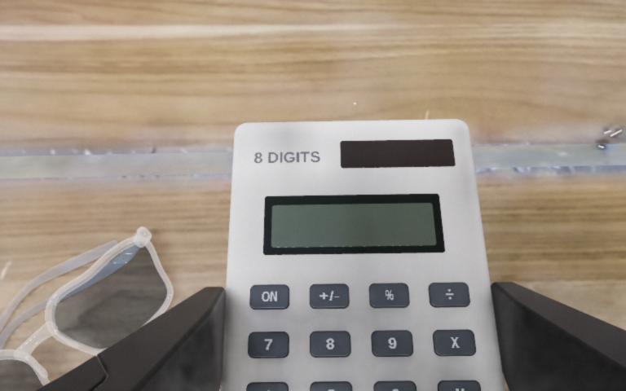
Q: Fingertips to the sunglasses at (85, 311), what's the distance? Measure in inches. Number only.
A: 7.5
